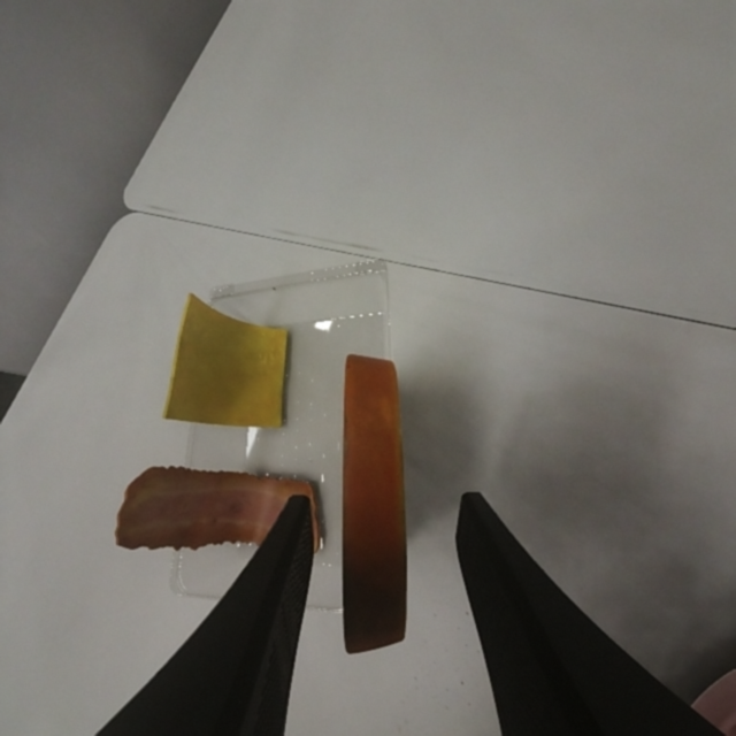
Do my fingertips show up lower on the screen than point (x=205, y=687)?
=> No.
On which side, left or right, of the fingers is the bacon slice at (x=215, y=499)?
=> The bacon slice at (x=215, y=499)? left.
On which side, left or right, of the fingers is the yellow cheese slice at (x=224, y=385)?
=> The yellow cheese slice at (x=224, y=385)? left.
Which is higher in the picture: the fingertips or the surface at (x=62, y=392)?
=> In the picture, the surface at (x=62, y=392) appears higher than the fingertips.
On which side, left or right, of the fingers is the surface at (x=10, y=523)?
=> The surface at (x=10, y=523)? left.
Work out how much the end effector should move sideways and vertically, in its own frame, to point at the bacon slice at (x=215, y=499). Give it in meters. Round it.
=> Move the gripper 0.11m left and 0.08m down.
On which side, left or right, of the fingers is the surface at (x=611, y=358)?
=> The surface at (x=611, y=358)? right.
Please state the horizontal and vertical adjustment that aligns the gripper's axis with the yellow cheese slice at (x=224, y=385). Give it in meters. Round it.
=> The gripper should go 0.11m left and 0.02m down.
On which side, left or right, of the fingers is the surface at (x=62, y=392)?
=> The surface at (x=62, y=392)? left.
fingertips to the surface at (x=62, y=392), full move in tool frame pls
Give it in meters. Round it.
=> Move 0.31m left, 0.07m down and 0.21m forward.
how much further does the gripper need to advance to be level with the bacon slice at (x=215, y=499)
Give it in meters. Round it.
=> Roughly 0.09m.
